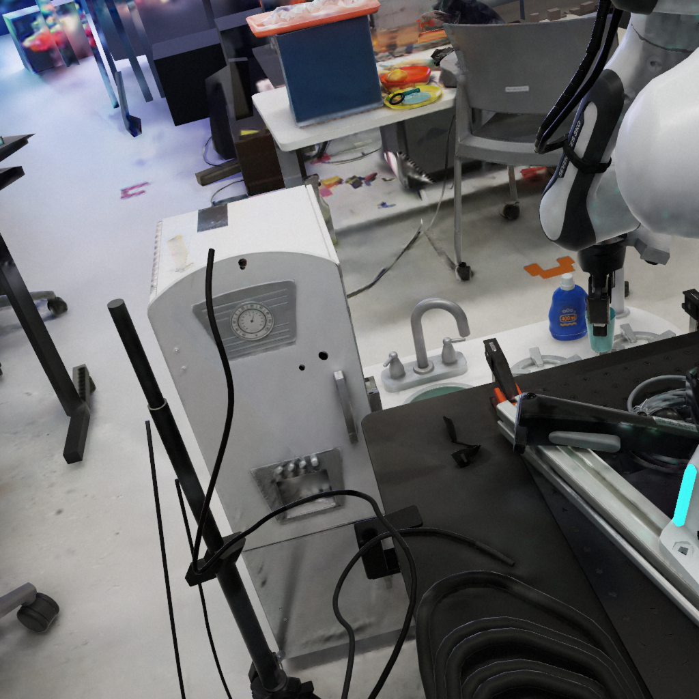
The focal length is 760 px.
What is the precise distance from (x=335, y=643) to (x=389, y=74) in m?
1.779

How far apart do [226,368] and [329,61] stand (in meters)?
1.803

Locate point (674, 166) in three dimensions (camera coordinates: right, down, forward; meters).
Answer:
(0.183, -0.103, 0.428)

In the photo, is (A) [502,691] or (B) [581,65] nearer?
(A) [502,691]

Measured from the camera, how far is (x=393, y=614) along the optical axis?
1.388 metres

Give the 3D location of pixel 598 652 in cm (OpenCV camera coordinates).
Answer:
(20.1, 24.4, 61.0)

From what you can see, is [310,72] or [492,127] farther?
[492,127]

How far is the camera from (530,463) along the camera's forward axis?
79.9cm

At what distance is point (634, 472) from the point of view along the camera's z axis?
769 millimetres

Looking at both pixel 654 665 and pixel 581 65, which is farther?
pixel 581 65

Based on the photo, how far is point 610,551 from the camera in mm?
693

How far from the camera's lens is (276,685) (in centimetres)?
98.4

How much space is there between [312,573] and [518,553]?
639 mm

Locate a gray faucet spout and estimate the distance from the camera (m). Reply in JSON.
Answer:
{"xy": [453, 306], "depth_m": 1.280}

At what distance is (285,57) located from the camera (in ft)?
7.192

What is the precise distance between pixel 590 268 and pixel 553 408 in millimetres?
506

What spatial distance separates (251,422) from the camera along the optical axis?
1.096m

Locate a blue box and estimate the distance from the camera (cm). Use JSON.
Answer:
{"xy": [325, 58], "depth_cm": 221.3}

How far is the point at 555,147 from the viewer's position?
928 mm
